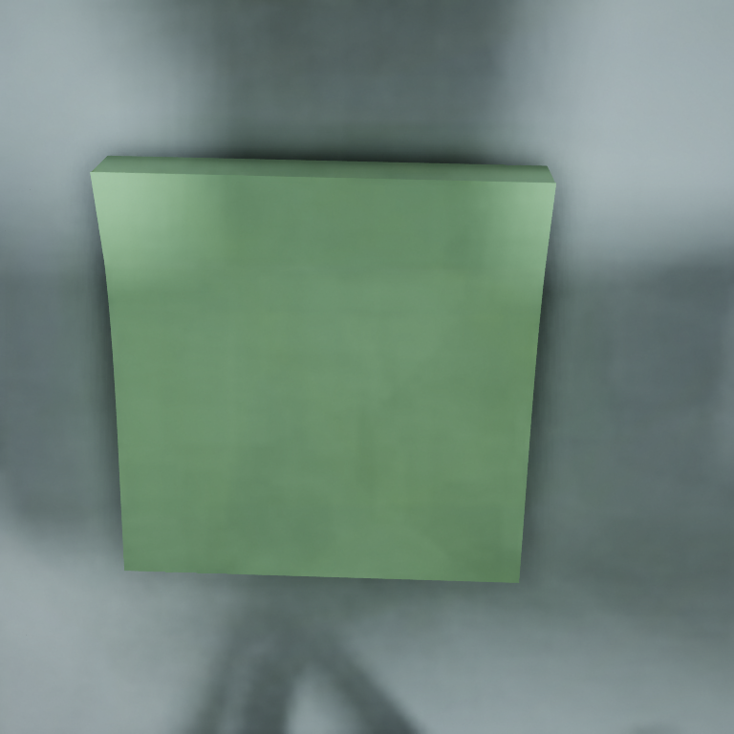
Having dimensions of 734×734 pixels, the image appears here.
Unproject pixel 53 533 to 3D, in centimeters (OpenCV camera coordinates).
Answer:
(-7.1, 3.8, 19.3)

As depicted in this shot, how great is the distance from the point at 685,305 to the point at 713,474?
0.041m

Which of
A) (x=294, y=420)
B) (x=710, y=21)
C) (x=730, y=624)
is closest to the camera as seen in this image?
(x=710, y=21)

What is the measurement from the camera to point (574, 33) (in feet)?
0.441

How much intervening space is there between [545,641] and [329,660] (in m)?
0.053

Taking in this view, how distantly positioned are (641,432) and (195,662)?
0.123 meters

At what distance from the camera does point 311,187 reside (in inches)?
5.47

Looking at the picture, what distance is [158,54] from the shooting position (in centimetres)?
13.8

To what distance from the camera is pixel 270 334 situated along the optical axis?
0.151 m

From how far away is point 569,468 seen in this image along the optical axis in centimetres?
17.8

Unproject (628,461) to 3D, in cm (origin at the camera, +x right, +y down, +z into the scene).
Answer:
(5.4, 2.0, 17.7)

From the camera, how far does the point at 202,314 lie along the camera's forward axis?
0.150 meters

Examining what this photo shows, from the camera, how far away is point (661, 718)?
0.714 ft

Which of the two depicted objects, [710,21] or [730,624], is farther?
[730,624]

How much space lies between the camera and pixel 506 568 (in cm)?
16.2

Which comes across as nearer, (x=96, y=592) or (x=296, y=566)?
(x=296, y=566)

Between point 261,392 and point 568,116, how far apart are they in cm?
7.1
